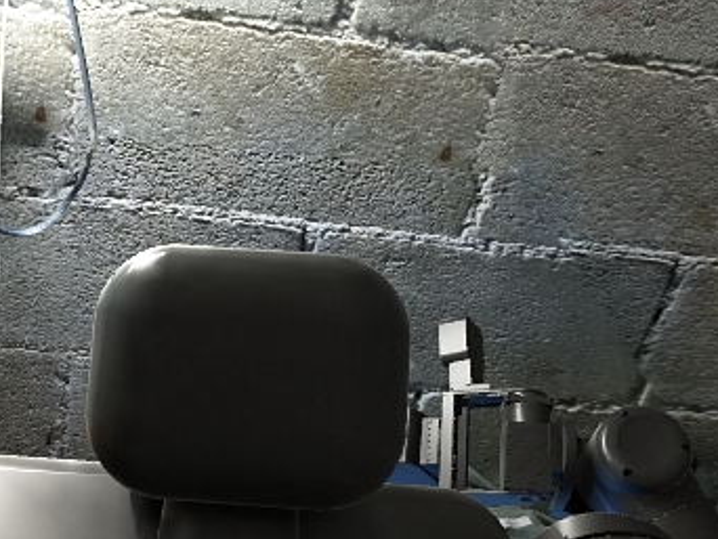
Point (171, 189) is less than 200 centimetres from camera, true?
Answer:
Yes
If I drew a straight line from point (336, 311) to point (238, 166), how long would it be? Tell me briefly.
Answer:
That's roughly 61.6 centimetres.
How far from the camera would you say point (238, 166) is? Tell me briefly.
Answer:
That's 104.3 centimetres.
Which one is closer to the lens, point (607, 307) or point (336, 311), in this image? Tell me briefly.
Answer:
It's point (336, 311).
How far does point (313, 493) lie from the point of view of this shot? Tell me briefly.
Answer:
Roughly 45.0 centimetres.
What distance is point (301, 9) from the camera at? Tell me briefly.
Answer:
About 95.8 centimetres.
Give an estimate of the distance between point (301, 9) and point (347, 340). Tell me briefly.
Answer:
I get 58.1 centimetres.
